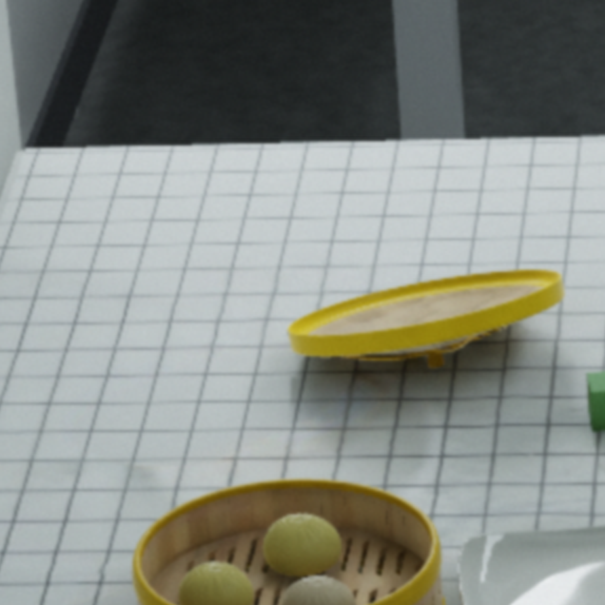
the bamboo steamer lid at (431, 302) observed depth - 12.9 feet
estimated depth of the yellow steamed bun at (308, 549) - 11.5 feet
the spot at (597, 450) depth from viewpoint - 12.2 feet
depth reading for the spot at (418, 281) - 13.1 feet
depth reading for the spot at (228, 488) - 11.7 feet
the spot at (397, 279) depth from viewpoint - 13.1 feet
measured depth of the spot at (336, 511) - 11.7 feet
